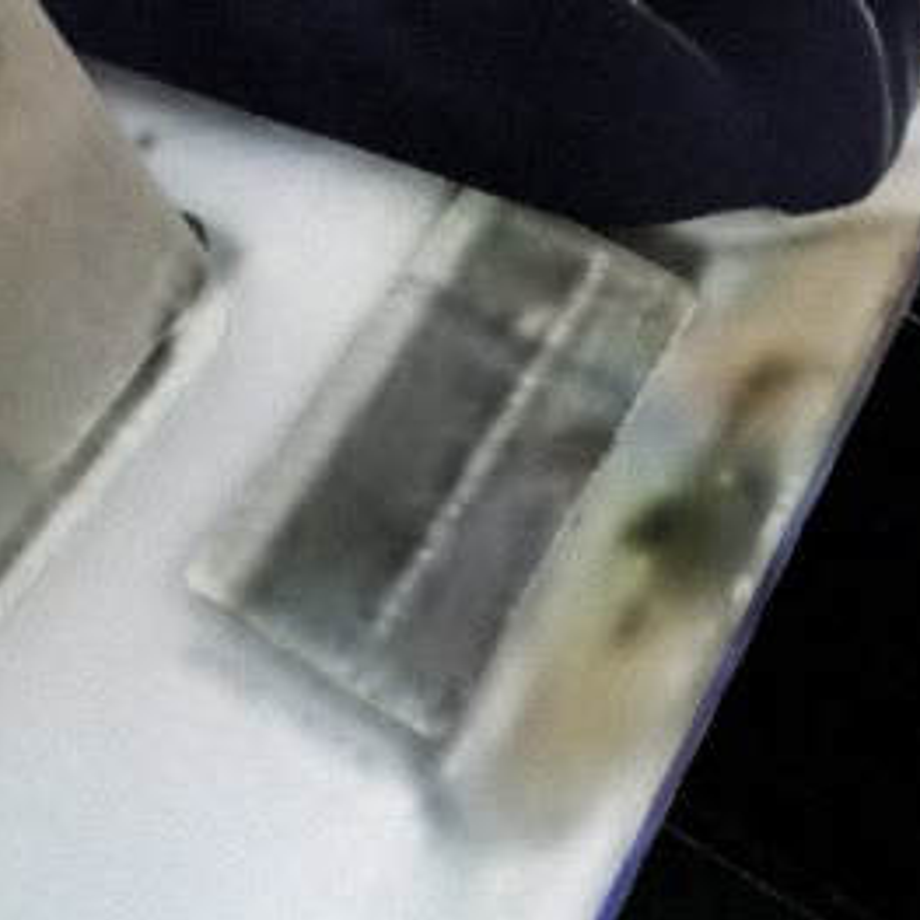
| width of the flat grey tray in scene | 2.3 in. |
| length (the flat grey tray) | 4.4 in. |
